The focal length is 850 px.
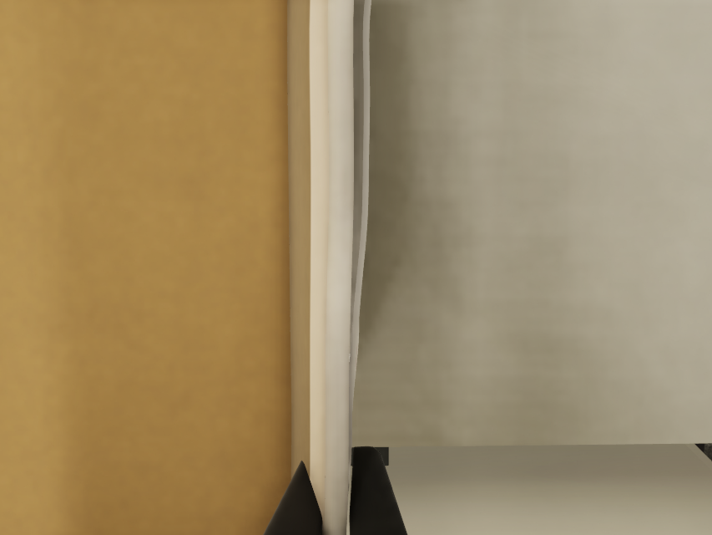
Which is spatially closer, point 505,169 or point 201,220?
point 201,220

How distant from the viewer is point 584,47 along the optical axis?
28.7 cm

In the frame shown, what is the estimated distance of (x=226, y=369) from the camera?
4.79 inches

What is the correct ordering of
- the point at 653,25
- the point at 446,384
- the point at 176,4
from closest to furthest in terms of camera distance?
the point at 176,4
the point at 653,25
the point at 446,384

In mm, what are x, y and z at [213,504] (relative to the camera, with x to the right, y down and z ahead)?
(-21, 35, 126)

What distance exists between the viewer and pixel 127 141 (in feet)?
0.39

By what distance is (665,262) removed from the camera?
300mm

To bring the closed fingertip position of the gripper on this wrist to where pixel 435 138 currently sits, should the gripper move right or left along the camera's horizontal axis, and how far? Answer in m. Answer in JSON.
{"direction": "right", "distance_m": 0.029}

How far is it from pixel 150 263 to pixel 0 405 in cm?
3.1

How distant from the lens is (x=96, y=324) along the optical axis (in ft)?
0.40

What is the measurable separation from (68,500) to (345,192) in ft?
0.23

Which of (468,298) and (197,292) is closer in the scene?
(197,292)

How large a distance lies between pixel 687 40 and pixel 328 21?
235 mm

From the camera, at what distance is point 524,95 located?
0.29m

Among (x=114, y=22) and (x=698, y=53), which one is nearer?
(x=114, y=22)

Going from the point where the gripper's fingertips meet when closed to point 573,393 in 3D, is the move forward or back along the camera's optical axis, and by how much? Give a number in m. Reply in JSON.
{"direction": "forward", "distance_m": 0.189}

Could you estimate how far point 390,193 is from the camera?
29.8 cm

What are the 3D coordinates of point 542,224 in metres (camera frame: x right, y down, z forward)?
(0.066, -0.015, 0.299)

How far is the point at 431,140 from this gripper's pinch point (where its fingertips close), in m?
0.19

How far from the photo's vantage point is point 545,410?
0.31m

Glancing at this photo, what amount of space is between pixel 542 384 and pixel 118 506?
21.1 centimetres

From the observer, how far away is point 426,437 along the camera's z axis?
0.32 meters

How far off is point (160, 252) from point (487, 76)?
196mm

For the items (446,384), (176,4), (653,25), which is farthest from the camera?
(446,384)

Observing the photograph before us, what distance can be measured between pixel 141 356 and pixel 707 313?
0.24 meters

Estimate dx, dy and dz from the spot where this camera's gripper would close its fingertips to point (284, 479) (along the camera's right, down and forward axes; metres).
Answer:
(-0.009, 0.002, 0.003)

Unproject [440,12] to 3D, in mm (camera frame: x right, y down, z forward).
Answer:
(28, -86, 286)
